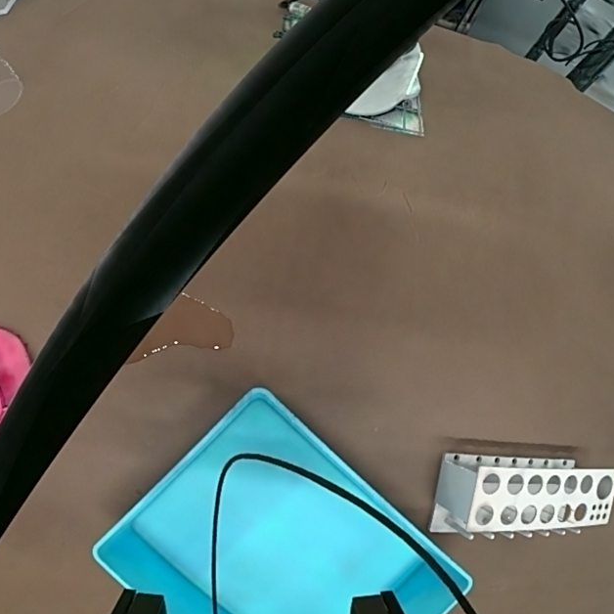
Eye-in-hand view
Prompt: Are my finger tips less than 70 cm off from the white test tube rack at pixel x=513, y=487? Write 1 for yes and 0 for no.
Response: 1

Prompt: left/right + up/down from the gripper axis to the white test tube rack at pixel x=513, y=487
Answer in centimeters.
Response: Go 30.9 cm to the right and 8.0 cm down.

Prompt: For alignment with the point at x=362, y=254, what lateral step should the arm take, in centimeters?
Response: Roughly 12.3 cm to the right.

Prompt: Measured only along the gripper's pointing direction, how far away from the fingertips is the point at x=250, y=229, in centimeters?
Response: Close to 34.6 cm.

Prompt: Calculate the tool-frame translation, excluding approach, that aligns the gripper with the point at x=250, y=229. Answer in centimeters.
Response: Aligning the claw with the point at x=250, y=229 in the end effector's frame takes 0.9 cm to the left and 23.3 cm up.

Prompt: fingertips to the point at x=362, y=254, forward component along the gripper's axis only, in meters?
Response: Estimated 0.344 m.

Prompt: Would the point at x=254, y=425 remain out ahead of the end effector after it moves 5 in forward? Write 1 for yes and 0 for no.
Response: 1

